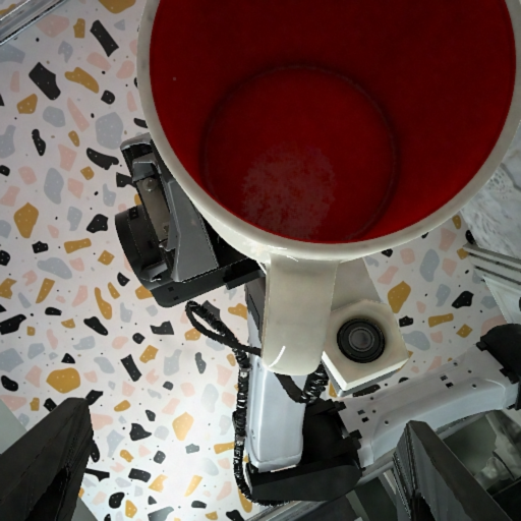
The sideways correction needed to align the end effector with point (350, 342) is 0.039 metres right.
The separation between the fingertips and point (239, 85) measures 0.124 metres.
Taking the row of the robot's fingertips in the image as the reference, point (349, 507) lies below it.
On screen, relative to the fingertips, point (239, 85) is higher.
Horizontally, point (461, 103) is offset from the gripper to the right.
